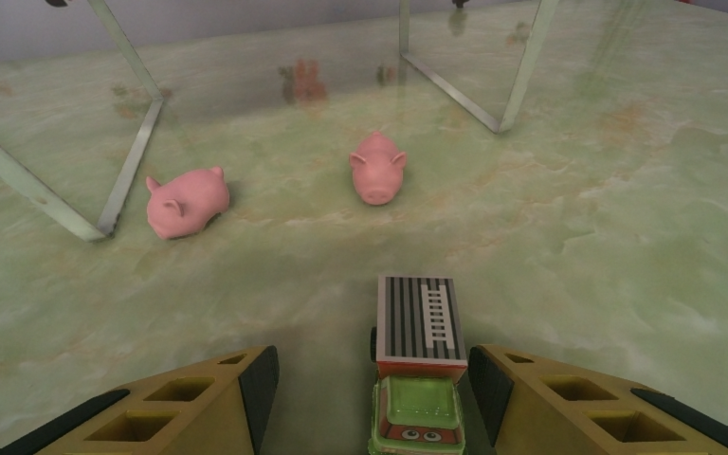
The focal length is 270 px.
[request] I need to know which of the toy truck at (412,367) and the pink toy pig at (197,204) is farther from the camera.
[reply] the pink toy pig
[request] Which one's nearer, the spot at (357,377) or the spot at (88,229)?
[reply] the spot at (357,377)
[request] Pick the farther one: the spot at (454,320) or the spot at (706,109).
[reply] the spot at (706,109)
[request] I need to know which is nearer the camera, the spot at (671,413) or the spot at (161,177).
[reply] the spot at (671,413)
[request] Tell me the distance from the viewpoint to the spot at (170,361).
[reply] 0.117m
